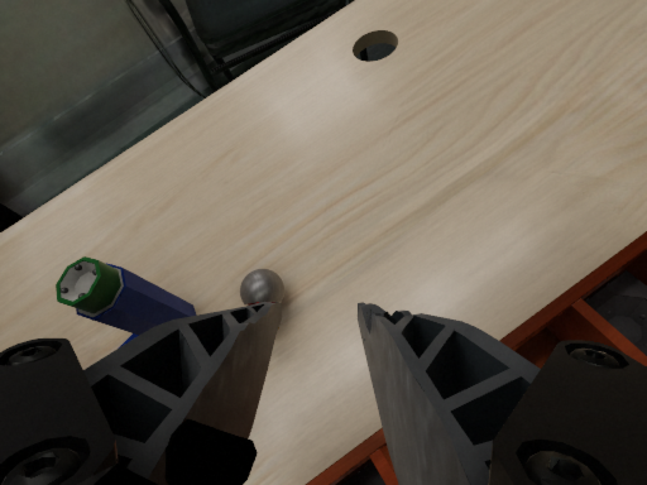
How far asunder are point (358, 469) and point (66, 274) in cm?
21.7

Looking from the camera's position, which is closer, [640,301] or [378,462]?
[378,462]

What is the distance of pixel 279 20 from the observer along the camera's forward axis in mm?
911

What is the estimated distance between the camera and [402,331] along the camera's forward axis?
0.220ft

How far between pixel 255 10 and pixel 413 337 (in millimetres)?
1035

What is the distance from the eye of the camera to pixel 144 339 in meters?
0.061

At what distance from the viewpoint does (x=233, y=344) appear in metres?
0.061

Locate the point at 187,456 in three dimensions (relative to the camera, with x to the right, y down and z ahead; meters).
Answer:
(-0.006, 0.009, 0.016)

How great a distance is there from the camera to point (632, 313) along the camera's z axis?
22.4 cm

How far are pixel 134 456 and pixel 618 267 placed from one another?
0.779 feet

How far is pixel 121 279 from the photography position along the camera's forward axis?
23.4 cm

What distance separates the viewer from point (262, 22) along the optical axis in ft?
2.954

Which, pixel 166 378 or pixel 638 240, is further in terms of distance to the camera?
pixel 638 240

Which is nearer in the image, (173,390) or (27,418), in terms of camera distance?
(27,418)

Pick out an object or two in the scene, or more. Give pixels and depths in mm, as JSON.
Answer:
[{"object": "green socket", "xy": [101, 282], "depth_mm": 219}]

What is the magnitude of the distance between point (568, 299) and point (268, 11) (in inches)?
37.40

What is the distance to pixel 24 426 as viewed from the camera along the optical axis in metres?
0.031

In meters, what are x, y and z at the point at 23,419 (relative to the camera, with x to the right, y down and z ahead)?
(-0.026, 0.016, 0.032)
